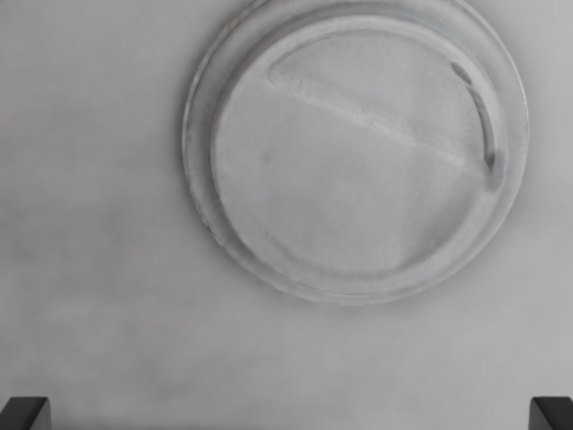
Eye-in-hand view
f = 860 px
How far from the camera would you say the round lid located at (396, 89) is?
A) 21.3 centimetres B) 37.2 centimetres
A) 21.3 centimetres
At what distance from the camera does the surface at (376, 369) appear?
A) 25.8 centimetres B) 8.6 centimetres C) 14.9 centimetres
A) 25.8 centimetres
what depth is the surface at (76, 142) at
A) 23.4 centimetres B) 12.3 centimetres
A) 23.4 centimetres
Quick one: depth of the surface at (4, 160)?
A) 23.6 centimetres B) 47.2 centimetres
A) 23.6 centimetres
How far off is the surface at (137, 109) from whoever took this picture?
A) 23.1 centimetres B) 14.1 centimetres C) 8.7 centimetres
A) 23.1 centimetres
